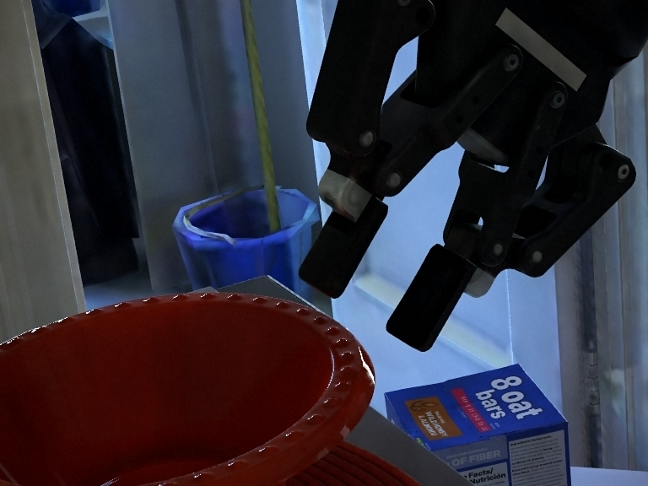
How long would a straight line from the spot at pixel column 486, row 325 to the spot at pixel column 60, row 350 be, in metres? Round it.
It's about 1.8 m.
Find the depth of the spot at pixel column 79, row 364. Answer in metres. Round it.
0.5 m or so.
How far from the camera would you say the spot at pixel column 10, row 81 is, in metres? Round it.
1.5 m.
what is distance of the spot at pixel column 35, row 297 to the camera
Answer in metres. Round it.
Approximately 1.5 m.
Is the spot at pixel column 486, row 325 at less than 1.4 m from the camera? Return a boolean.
false
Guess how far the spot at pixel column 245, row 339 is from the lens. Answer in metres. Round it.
Roughly 0.5 m.
